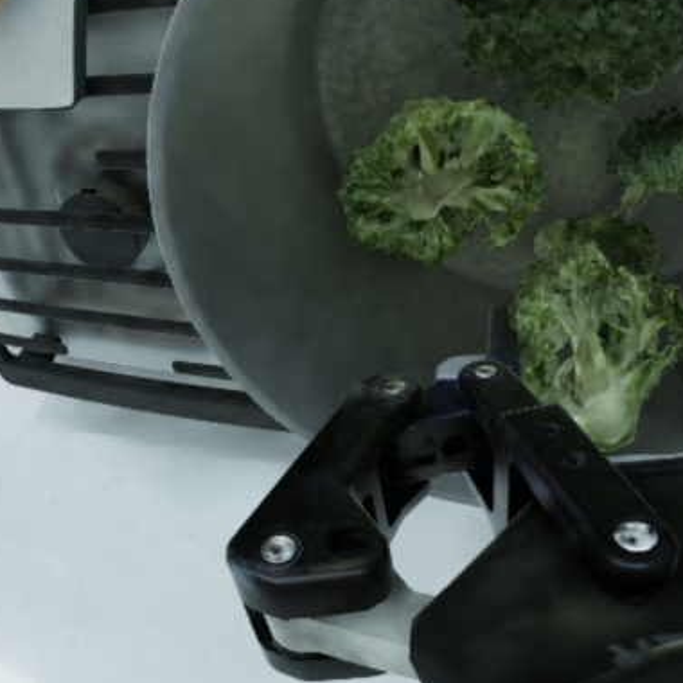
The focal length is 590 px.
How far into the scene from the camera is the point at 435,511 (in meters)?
0.381

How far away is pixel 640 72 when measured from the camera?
0.119 meters

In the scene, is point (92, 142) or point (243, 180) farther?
point (92, 142)

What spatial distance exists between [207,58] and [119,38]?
0.210 meters

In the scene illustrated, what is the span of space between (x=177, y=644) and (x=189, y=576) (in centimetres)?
4.8

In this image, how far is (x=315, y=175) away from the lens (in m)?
0.192

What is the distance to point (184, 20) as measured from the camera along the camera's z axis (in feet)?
0.257

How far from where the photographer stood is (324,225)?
19.4cm

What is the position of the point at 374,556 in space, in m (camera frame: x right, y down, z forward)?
(0.004, 0.030, 0.078)

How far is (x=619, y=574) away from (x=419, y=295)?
0.531 ft

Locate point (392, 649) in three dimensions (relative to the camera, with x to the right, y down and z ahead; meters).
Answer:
(0.005, 0.043, 0.074)

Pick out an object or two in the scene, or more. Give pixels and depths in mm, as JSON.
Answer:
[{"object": "broccoli floret", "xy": [612, 333], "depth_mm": 145}, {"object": "hob grate", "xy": [135, 392], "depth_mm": 374}]

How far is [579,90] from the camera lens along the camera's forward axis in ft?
0.411

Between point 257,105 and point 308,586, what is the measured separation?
0.119 metres

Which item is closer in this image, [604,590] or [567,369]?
[604,590]

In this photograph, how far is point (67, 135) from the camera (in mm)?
311

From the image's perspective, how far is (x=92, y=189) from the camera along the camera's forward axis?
0.306 m
